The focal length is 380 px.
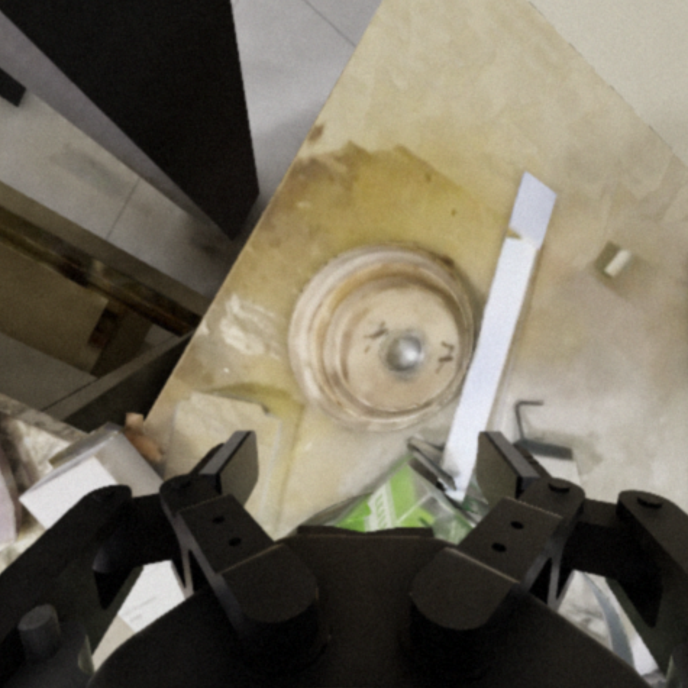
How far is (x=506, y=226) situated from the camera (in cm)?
20.7

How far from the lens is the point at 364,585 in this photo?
0.067m

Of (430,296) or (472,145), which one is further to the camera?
(472,145)

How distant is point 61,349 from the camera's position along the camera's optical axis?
0.584 metres

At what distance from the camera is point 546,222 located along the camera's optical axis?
0.206 metres

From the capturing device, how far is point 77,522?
86 millimetres

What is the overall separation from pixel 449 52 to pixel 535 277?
0.116 metres

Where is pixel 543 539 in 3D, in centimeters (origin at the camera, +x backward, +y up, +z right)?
(-7.0, -3.8, 3.8)

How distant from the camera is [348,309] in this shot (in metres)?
0.169

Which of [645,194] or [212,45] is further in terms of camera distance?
[212,45]

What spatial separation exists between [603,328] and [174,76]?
0.347 metres

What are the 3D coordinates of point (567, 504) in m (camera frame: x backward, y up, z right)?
(-0.089, -0.040, 0.054)

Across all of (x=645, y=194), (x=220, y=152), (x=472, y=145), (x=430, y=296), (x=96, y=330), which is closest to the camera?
(x=430, y=296)

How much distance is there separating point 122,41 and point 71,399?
0.294m

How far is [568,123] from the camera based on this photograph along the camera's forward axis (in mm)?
204

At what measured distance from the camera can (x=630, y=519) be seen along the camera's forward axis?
8.5cm

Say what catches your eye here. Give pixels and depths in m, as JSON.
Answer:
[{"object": "stepped wooden disc", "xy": [383, 329], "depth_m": 0.170}]

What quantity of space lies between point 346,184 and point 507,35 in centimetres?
10.2
